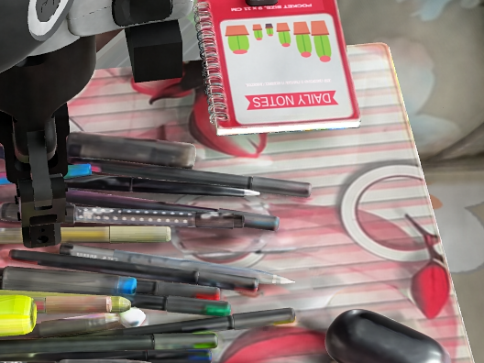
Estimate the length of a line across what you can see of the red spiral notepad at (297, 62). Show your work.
True size ≈ 9.6 cm
Edges: (203, 68), (349, 59)
Apparent size = √((349 − 203)² + (68 − 59)²) = 146 px
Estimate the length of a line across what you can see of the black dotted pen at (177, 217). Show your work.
True size ≈ 10.8 cm
Edges: (73, 214), (244, 219)
Apparent size = √((244 − 73)² + (219 − 214)²) = 171 px
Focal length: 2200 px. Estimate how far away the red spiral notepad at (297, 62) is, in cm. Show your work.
Depth = focal length × true size ÷ apparent size = 2200 × 9.6 ÷ 146 = 144.7 cm
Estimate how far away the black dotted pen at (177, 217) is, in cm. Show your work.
Depth = focal length × true size ÷ apparent size = 2200 × 10.8 ÷ 171 = 138.9 cm
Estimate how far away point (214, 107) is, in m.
1.43
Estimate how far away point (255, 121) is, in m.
1.42
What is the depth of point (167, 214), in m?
1.39
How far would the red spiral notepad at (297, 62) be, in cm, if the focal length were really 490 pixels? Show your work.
Depth = focal length × true size ÷ apparent size = 490 × 9.6 ÷ 146 = 32.2 cm
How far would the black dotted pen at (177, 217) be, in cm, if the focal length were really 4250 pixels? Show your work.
Depth = focal length × true size ÷ apparent size = 4250 × 10.8 ÷ 171 = 268.4 cm
